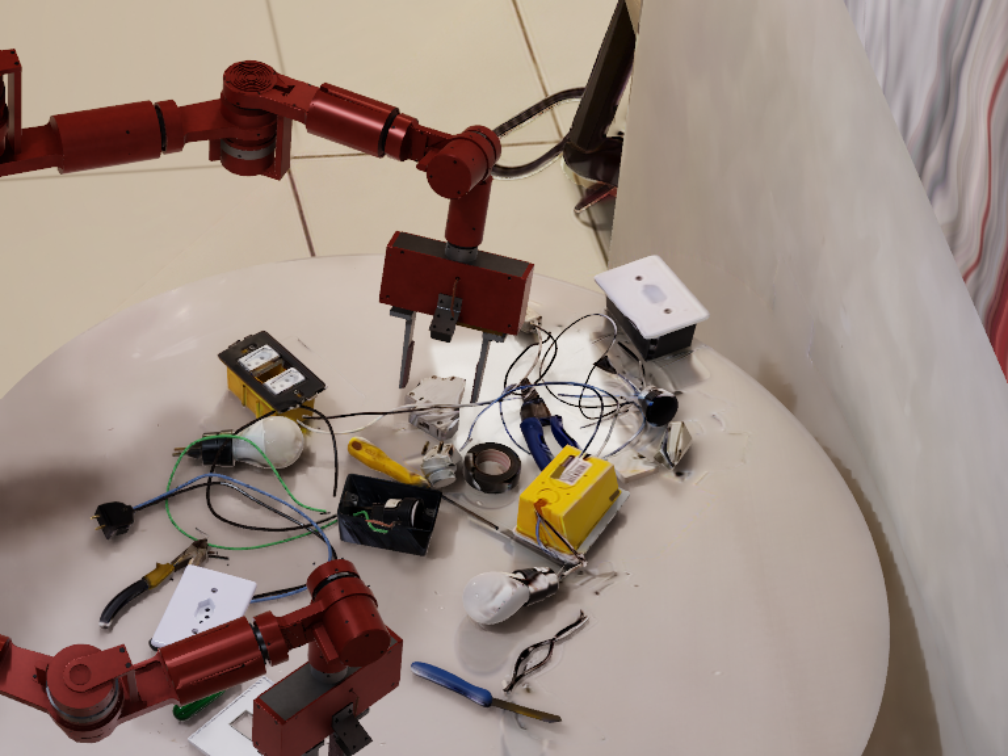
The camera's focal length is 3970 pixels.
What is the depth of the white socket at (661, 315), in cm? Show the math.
True size ≈ 12.1 cm
Edge pixels: (625, 265), (684, 347)
Size in pixels = √((684 - 625)² + (347 - 265)²) = 101 px
Distance from the camera = focal length × true size / size in pixels = 3970 × 12.1 / 101 = 475.6 cm
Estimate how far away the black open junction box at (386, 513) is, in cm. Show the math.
True size ≈ 7.6 cm
Edge pixels: (380, 548), (393, 481)
Size in pixels = √((393 - 380)² + (548 - 481)²) = 68 px
Distance from the camera = focal length × true size / size in pixels = 3970 × 7.6 / 68 = 443.7 cm
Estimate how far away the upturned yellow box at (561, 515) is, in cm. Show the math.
True size ≈ 11.9 cm
Edge pixels: (541, 548), (598, 458)
Size in pixels = √((598 - 541)² + (548 - 458)²) = 107 px
Distance from the camera = focal length × true size / size in pixels = 3970 × 11.9 / 107 = 441.5 cm
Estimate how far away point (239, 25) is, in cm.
621.2
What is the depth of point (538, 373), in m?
4.603
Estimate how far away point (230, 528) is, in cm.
439.2
